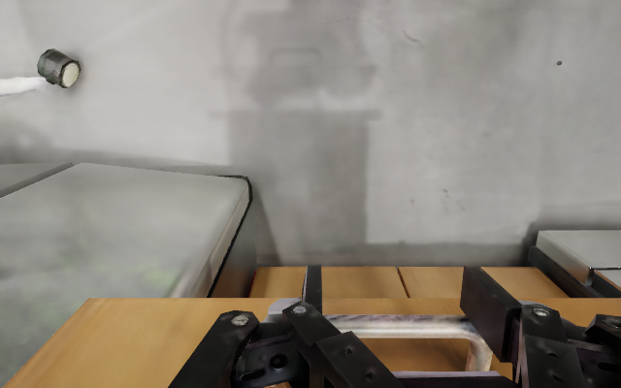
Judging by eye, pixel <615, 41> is eight hundred seven millimetres from the camera.
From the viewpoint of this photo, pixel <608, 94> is eight hundred forty-five millimetres away.
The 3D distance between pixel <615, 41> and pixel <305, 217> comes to eight hundred seventeen millimetres.
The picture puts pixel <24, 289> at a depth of four hundred five millimetres.
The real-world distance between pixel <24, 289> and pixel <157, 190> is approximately three hundred thirty-seven millimetres.
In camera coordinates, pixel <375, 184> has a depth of nine hundred twenty-seven millimetres.
